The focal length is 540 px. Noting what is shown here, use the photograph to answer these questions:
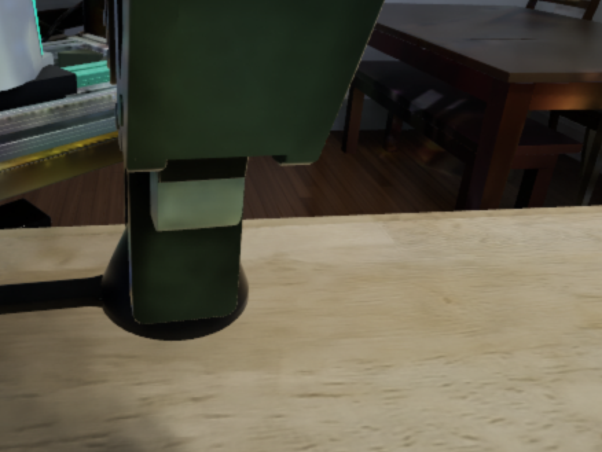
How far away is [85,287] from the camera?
12.3cm

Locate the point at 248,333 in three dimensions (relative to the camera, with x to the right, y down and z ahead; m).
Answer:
(-0.021, 0.038, 0.202)

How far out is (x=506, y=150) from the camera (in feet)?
5.217

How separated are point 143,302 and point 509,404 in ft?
0.438

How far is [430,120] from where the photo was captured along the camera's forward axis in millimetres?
1978

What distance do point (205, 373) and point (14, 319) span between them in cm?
7.4

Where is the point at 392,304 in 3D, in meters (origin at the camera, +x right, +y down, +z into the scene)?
(0.033, 0.029, 0.228)

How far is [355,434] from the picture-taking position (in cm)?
17.2

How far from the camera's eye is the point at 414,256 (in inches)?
10.30

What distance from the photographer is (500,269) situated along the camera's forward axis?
260mm

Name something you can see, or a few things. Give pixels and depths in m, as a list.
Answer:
- dining table (505, 51): 1.704 m

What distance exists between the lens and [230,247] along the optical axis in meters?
0.106

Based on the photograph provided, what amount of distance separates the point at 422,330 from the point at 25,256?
0.541ft

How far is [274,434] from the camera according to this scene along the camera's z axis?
0.548ft

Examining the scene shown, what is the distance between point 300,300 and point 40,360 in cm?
9.8
